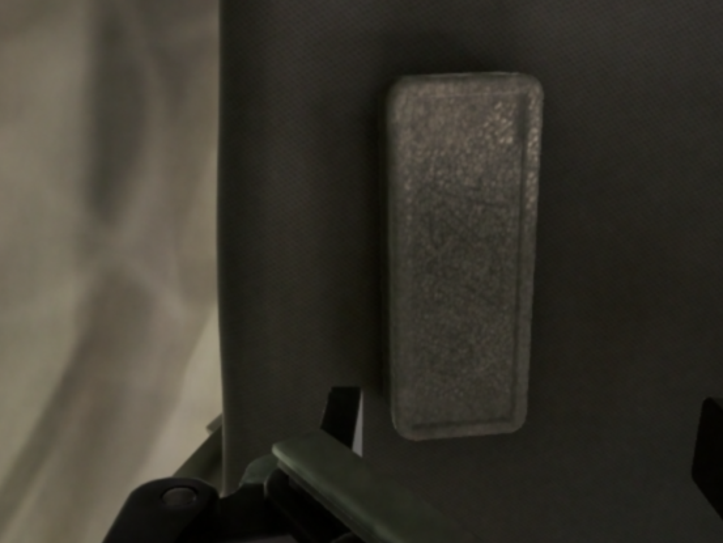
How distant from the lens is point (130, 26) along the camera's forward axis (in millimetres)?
366

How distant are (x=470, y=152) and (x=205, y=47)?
0.338m

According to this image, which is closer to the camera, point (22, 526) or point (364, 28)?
point (364, 28)

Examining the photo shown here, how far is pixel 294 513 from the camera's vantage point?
10.7 centimetres

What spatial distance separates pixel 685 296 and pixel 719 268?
1.6 cm

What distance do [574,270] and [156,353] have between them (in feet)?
1.267

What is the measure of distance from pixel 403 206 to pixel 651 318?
4.62 inches

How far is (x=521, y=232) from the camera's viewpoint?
0.792 ft

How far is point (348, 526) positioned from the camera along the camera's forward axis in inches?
3.76

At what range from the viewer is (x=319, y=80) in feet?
0.832

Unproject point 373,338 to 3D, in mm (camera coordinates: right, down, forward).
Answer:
(5, 26, 279)

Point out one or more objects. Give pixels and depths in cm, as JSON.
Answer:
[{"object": "gray eraser block", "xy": [441, 372], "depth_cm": 25.4}]

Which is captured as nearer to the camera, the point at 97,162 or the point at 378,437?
the point at 378,437

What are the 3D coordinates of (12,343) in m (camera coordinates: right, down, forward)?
(-0.146, 0.030, 0.308)

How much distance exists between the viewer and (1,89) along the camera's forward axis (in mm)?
258

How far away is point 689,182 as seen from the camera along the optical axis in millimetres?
266

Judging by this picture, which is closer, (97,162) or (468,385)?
(468,385)

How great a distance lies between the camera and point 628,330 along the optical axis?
0.282m
